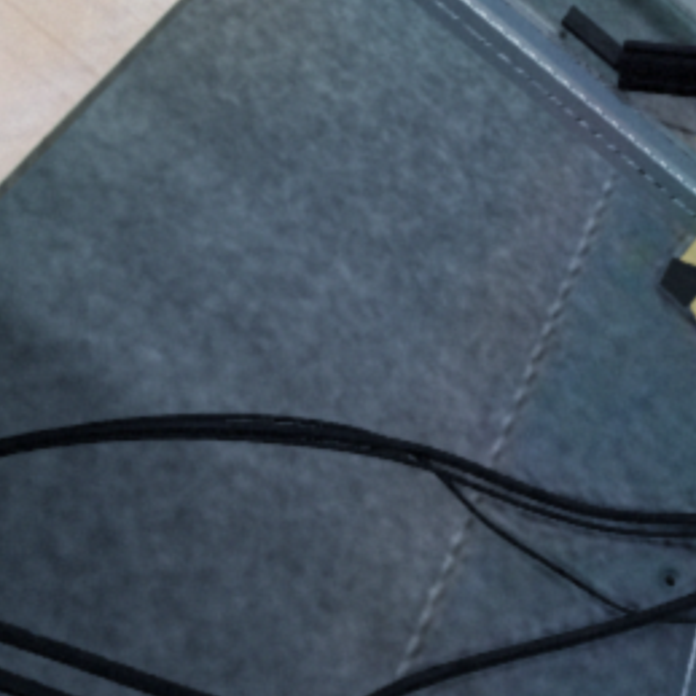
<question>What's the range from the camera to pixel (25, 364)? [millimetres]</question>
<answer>roughly 945 millimetres</answer>
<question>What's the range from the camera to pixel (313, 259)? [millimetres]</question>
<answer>roughly 1111 millimetres</answer>
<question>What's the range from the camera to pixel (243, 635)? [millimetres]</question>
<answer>roughly 935 millimetres</answer>
